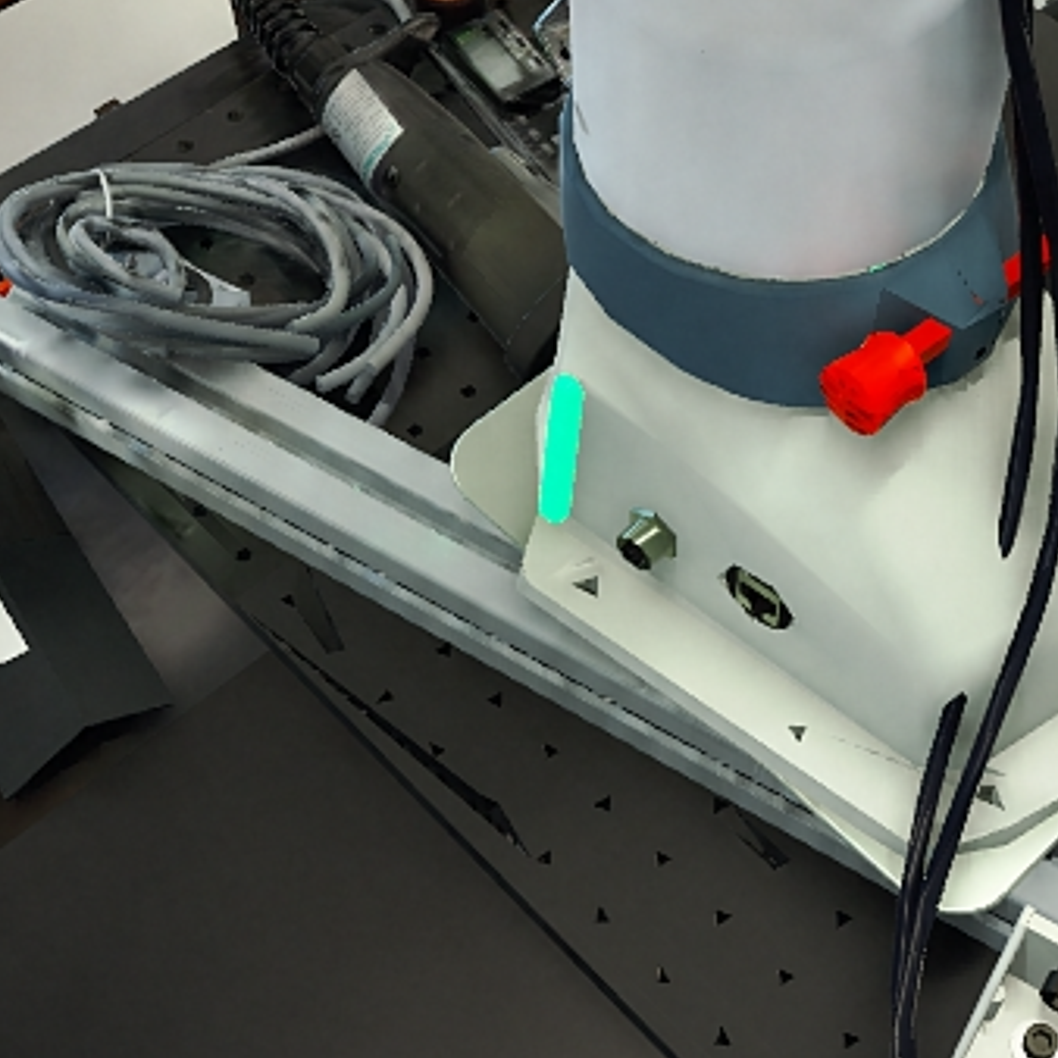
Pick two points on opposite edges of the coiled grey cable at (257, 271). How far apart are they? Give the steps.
Physical size ≈ 14.8 cm
Endpoints: (16, 192), (421, 325)
Size in the image = √((421 - 16)² + (325 - 192)²) = 426 px
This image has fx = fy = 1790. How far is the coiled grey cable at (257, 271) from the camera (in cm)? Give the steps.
Distance from the camera = focal length × physical size / size in the image = 1790 × 14.8 / 426 = 62.2 cm
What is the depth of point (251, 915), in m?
0.55
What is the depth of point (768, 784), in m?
0.53
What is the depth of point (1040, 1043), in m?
0.50
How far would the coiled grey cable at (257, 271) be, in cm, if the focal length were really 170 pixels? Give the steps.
Distance from the camera = focal length × physical size / size in the image = 170 × 14.8 / 426 = 5.9 cm
